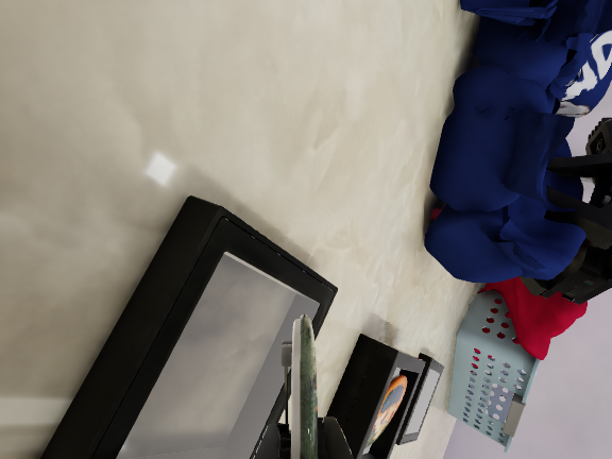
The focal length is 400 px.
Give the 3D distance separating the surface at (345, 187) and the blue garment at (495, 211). 0.104 meters
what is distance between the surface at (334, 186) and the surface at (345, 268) 0.042 meters
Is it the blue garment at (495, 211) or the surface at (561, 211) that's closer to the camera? the blue garment at (495, 211)
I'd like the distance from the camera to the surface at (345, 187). 0.151 meters
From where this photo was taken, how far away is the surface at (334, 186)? 0.144 meters
